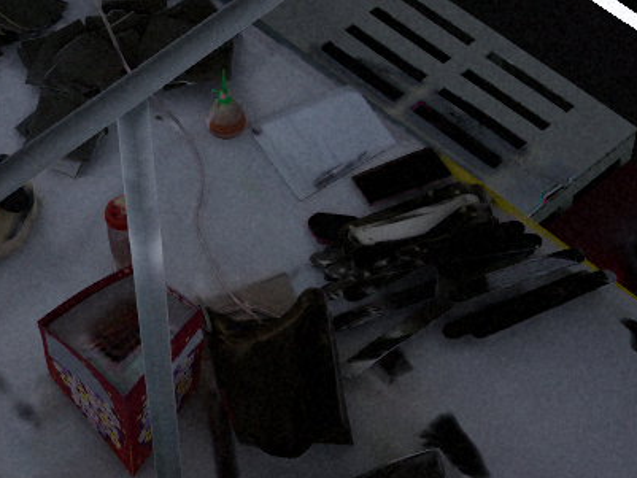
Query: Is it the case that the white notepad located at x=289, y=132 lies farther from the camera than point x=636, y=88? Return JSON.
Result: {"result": false}
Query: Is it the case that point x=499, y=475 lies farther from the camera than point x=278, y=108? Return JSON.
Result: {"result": false}
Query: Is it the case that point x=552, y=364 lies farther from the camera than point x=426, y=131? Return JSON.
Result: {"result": false}
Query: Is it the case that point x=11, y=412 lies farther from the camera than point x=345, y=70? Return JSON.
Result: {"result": false}
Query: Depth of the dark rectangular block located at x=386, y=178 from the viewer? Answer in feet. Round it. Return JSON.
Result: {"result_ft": 12}
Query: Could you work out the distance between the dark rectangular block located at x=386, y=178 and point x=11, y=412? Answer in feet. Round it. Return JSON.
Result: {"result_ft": 3}
